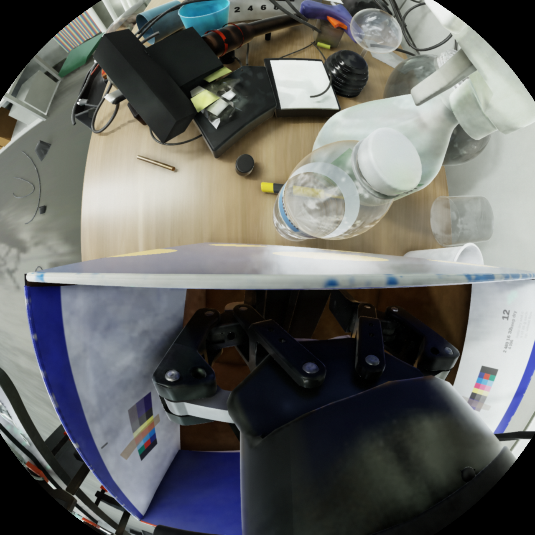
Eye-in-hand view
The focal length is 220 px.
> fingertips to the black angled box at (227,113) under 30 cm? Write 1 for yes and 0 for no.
1
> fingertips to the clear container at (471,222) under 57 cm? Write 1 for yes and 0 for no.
1
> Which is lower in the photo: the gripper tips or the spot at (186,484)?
the spot at (186,484)
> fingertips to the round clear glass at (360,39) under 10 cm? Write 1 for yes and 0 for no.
0
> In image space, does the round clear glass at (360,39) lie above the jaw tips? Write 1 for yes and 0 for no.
1
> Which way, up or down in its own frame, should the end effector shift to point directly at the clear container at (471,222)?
up
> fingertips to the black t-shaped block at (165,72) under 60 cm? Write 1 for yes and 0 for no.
1
